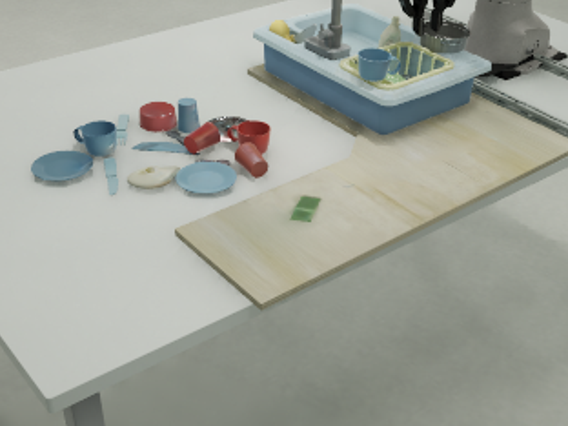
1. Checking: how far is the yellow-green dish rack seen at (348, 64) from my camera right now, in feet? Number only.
5.0
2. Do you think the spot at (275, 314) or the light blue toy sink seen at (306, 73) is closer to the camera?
light blue toy sink seen at (306, 73)
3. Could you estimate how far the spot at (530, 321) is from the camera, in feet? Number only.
7.2
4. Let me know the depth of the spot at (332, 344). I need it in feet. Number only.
6.9
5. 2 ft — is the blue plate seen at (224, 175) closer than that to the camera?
No.
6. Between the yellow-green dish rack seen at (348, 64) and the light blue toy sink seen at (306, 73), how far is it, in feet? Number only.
0.3
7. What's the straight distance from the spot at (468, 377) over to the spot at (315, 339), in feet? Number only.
1.3
